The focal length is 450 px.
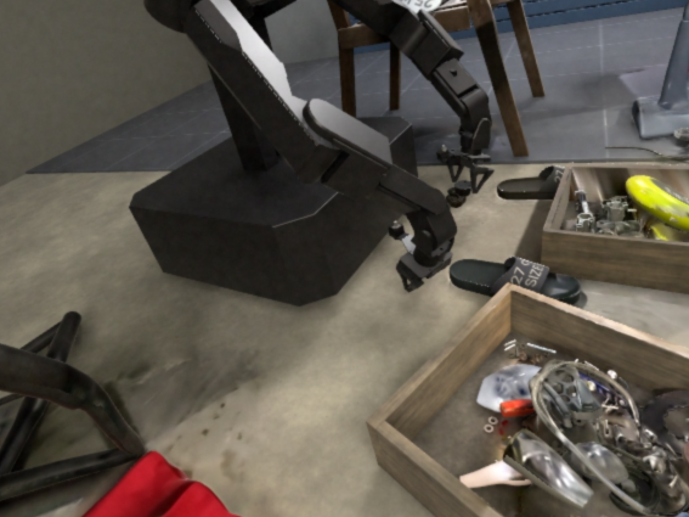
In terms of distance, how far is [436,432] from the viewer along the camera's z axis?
712 mm

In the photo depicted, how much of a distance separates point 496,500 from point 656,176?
853mm

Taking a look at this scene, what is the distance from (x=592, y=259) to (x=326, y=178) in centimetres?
56.9

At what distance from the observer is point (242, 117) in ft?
3.505

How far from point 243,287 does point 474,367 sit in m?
0.560

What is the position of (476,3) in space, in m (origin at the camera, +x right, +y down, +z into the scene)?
(0.371, -0.717, 1.263)

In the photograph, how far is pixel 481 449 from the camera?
0.675 m

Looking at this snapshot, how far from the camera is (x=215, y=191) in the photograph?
1090 millimetres

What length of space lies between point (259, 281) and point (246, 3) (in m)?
0.562

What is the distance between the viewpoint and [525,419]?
685 millimetres

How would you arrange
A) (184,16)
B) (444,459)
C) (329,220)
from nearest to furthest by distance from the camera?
1. (444,459)
2. (184,16)
3. (329,220)

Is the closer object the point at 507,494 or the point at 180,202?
the point at 507,494

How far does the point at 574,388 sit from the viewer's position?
63.2 centimetres

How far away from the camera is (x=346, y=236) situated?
1001 mm

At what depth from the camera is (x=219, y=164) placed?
124.9 cm

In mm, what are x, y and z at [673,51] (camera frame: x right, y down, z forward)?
(975, -612, 1340)

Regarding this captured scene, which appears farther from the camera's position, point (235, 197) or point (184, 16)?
point (235, 197)
